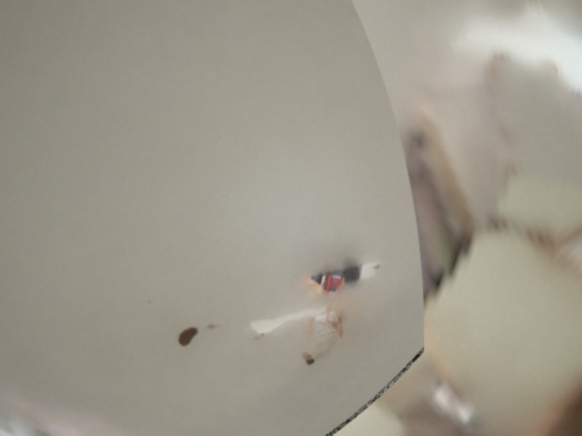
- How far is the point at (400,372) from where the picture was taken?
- 1.179 metres
